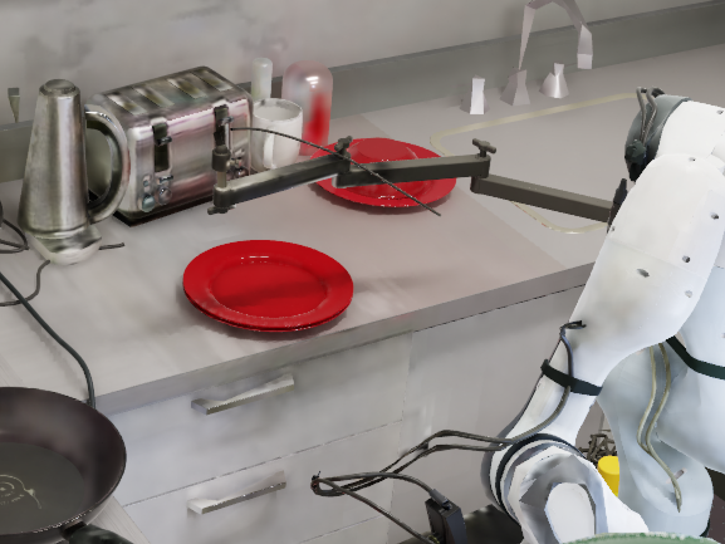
- Estimate the camera's range to the spot at 660,253. (Unit: m)
- Looks like 1.66 m.
- So how far away from us is the metal jug at 50,197 in this picture? (Unit: m)
- It's about 2.62 m away.
- How far is the red plate at 280,275 from where the picture was taken? (Unit: m)
- 2.62 m or so.
- how far between the metal jug at 50,197 and the red plate at 280,275
(Unit: m)
- I'd say 0.38 m.
- Which is closer to where the photo was taken from, the spot at 545,30 or the spot at 509,351?
- The spot at 509,351 sits closer.
- What depth does the camera see the spot at 194,73 at? (Unit: m)
- I'd say 2.85 m.
- How far does the spot at 362,131 lie from the point of view of this shot? (Unit: m)
- The camera is 3.14 m from the spot at 362,131.
